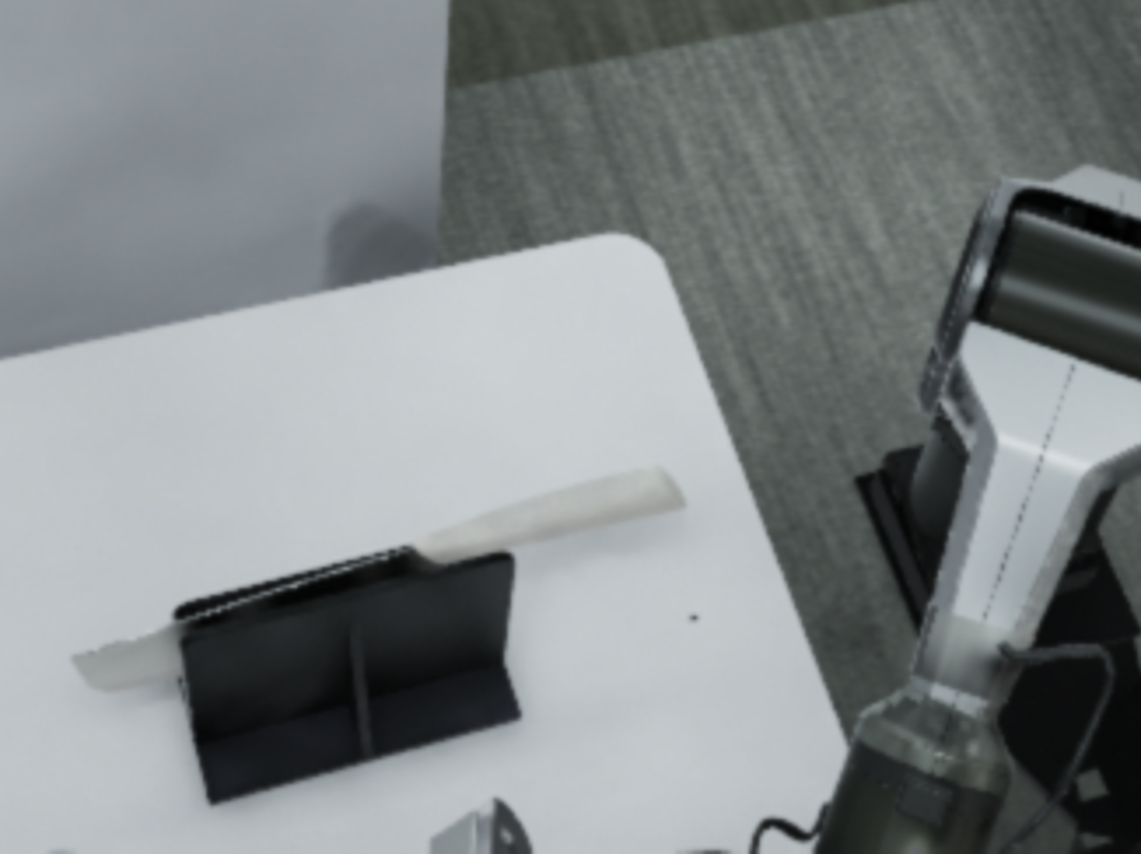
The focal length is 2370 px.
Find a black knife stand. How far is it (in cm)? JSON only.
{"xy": [456, 617], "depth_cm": 113.4}
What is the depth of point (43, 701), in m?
1.17
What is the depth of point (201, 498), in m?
1.24
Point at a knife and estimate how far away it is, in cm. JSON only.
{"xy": [554, 519], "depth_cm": 108.9}
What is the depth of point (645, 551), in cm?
124.6
